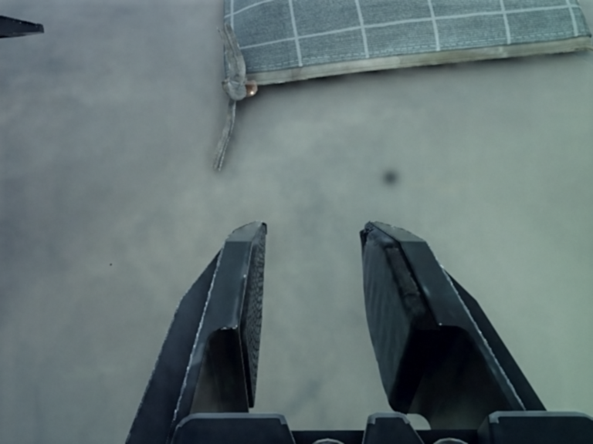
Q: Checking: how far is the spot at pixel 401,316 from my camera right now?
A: The depth is 63 mm.
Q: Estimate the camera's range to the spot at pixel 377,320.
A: I'd say 79 mm.
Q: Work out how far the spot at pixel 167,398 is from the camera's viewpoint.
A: The spot at pixel 167,398 sits about 50 mm away.
